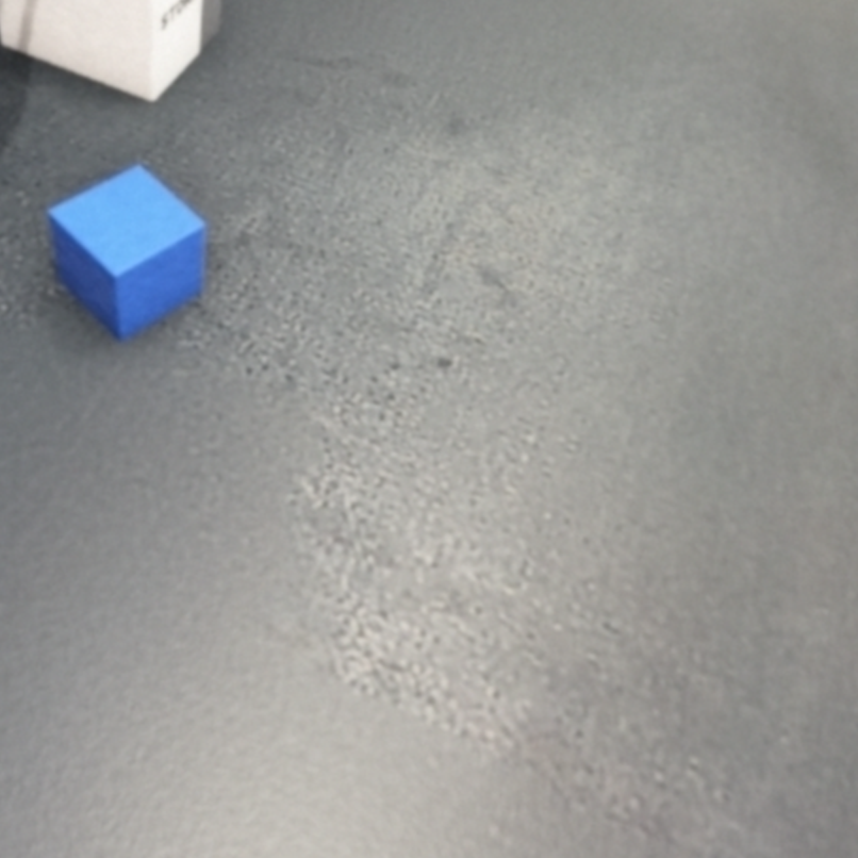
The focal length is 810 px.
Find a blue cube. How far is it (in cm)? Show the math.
Pixel: (123, 255)
Edge pixels: (92, 188), (169, 312)
Apparent size = sqrt((169 - 92)^2 + (312 - 188)^2) = 146 px
True size ≈ 4.0 cm
Distance = focal length * true size / apparent size = 810 * 4.0 / 146 = 22.2 cm
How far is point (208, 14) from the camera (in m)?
0.300
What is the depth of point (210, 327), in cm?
23.4
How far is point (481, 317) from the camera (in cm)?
25.3
